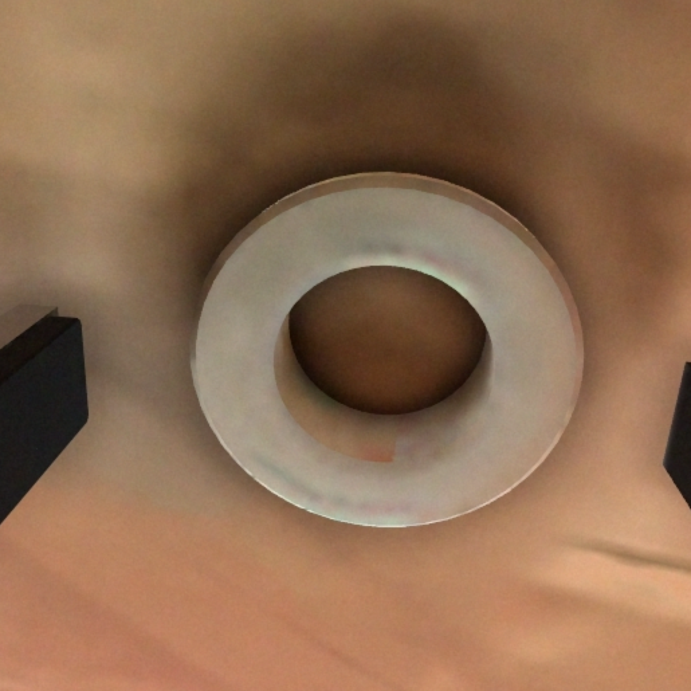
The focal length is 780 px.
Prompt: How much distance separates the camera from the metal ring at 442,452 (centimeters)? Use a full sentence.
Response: The range from the camera to the metal ring at 442,452 is 8.5 cm.

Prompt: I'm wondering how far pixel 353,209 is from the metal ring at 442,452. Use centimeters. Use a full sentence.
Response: The metal ring at 442,452 and pixel 353,209 sit about 2.9 cm from each other.

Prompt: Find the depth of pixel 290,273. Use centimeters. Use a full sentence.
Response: The camera sees pixel 290,273 at a depth of 7.7 cm.

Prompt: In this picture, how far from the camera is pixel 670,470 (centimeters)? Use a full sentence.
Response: Pixel 670,470 appears at a camera distance of 8.2 cm.

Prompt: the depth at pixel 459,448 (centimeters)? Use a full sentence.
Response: Relative to the camera, pixel 459,448 sits at a depth of 8.5 cm.

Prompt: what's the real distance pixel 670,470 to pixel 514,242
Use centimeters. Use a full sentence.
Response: The 3D distance between pixel 670,470 and pixel 514,242 comes to 3.0 cm.

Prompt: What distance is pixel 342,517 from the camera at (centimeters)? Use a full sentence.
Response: The camera depth at pixel 342,517 is 8.9 cm.

